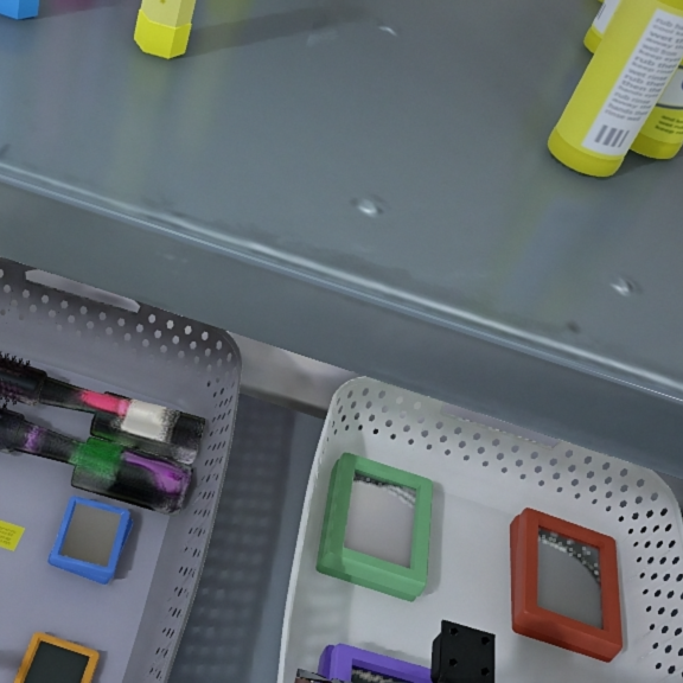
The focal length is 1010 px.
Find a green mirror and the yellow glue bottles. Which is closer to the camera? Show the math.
Green mirror: at (382, 548), depth ≈ 69.1 cm
Yellow glue bottles: at (642, 42), depth ≈ 33.2 cm
Comparison: 33.2 < 69.1
Closer to the camera: yellow glue bottles
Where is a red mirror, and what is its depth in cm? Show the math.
Location: (559, 549)
Endpoints: (515, 581), (618, 585)
Apparent span = √((618 - 515)² + (585 - 581)²) = 103 px
Actual span ≈ 7.5 cm
Distance from the camera = focal length × actual span / apparent span = 1010 × 7.5 / 103 = 73.5 cm
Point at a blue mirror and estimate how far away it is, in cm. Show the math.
Location: (82, 536)
Endpoints: (59, 528), (122, 545)
Apparent span = √((122 - 59)² + (545 - 528)²) = 65 px
Actual span ≈ 4.2 cm
Distance from the camera = focal length × actual span / apparent span = 1010 × 4.2 / 65 = 65.3 cm
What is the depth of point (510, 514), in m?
0.771
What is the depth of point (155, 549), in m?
0.672
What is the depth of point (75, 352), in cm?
77.3
